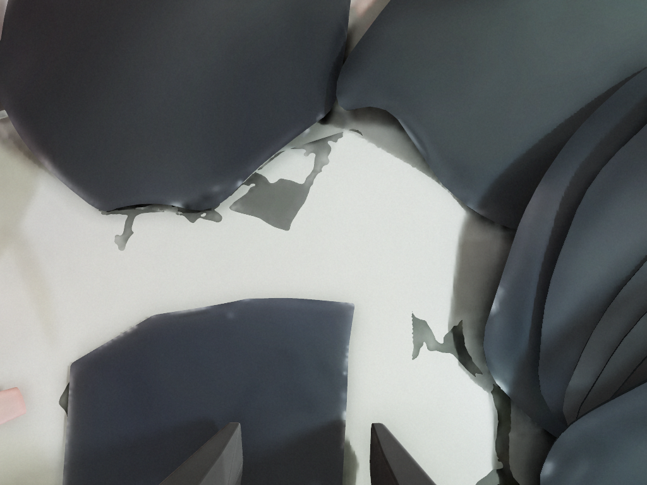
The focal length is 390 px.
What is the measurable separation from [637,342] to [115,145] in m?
0.164

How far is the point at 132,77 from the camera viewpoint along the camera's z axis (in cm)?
12.8

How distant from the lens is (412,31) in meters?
0.133

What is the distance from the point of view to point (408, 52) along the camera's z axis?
0.131m

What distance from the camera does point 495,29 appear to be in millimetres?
124

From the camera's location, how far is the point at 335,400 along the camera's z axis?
10.9cm

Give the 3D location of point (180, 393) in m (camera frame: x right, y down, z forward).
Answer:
(-0.042, 0.044, 0.112)

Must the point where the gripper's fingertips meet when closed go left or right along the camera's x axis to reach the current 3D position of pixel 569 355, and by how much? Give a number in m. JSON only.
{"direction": "right", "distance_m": 0.068}

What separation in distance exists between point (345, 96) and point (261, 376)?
9.8cm

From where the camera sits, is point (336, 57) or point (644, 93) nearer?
point (644, 93)

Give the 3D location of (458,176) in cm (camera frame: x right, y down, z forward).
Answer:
(4.7, -2.3, 13.6)

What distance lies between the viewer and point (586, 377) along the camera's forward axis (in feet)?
0.318

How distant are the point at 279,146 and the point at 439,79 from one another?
58mm

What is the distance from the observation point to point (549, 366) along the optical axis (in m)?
0.101

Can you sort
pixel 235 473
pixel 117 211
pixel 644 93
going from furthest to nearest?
pixel 117 211 > pixel 644 93 > pixel 235 473

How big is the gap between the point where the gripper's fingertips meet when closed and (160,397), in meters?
0.045

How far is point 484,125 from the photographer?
5.10 inches

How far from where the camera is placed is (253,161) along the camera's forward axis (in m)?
0.136

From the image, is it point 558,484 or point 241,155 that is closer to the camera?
point 558,484

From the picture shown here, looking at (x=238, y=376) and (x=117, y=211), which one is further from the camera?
(x=117, y=211)

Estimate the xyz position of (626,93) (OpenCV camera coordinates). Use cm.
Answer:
(9.0, -4.4, 11.5)

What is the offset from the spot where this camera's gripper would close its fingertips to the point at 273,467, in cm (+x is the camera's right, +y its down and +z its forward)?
(-0.9, 0.9, 0.5)

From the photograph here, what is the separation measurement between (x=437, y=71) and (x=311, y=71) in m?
0.045

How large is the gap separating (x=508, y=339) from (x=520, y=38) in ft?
0.306

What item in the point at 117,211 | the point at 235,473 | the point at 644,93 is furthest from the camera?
the point at 117,211
